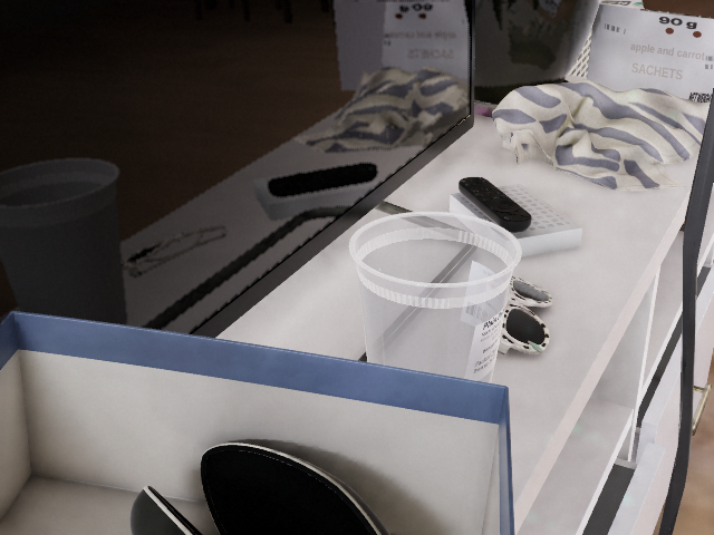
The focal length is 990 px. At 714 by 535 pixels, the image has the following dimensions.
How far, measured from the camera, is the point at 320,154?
0.861m

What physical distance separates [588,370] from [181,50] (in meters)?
0.396

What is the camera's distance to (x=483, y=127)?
1312 mm

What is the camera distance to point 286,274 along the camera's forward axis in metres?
0.835

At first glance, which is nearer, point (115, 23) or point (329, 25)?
point (115, 23)

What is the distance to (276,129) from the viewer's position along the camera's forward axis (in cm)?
78.6

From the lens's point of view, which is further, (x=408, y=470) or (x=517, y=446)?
(x=517, y=446)

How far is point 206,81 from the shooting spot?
0.690m

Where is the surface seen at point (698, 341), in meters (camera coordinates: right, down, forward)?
(0.463, 0.101, 1.336)

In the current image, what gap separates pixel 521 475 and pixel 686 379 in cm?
30.6

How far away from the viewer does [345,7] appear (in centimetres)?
85.7

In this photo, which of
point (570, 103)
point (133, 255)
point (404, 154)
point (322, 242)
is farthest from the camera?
point (570, 103)

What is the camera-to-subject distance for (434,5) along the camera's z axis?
103.5cm

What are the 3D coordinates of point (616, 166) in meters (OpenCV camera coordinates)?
(0.303, -0.118, 1.152)

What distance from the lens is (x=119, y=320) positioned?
646mm

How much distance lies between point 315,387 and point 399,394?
45 mm

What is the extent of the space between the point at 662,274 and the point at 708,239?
0.156m

